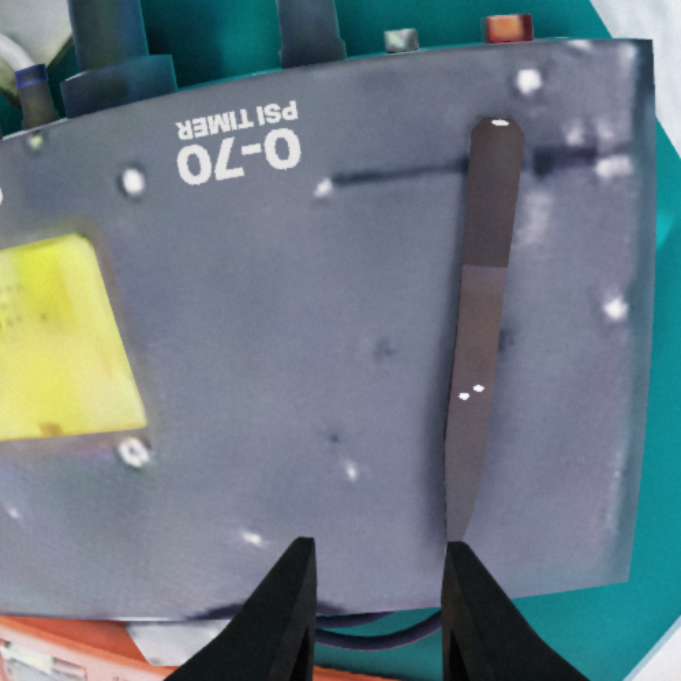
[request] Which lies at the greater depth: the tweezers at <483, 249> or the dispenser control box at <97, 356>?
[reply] dispenser control box
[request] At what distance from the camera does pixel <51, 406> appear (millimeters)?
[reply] 158
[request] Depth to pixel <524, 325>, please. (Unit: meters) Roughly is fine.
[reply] 0.14
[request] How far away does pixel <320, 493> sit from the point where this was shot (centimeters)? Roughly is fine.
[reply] 16
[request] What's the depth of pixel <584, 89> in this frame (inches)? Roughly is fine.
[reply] 5
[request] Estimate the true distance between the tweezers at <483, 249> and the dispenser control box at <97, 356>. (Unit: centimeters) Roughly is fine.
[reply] 9
